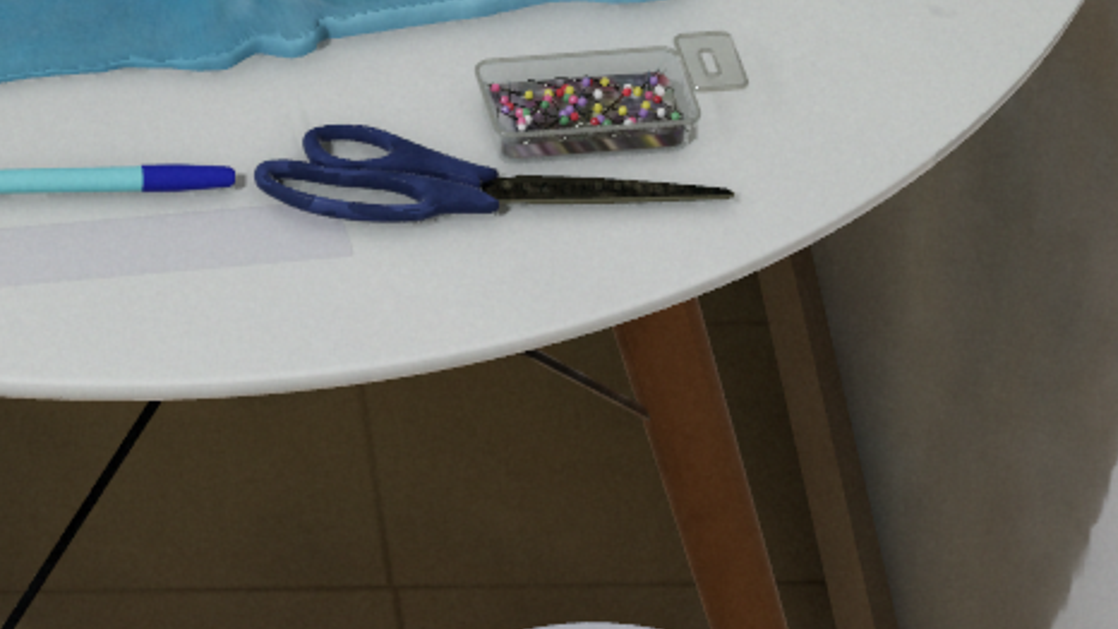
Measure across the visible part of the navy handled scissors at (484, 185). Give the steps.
Physical size ≈ 16.3 cm
Edges: (260, 163), (644, 201)
Apparent size = √((644 - 260)² + (201 - 163)²) = 386 px
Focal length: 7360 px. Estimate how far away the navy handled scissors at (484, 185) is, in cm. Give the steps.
Depth = focal length × physical size / apparent size = 7360 × 16.3 / 386 = 310.8 cm
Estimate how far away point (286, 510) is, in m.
4.132
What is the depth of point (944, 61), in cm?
319.7
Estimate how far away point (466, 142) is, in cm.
313.5
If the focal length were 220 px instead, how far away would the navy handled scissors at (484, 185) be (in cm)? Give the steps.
Depth = focal length × physical size / apparent size = 220 × 16.3 / 386 = 9.3 cm
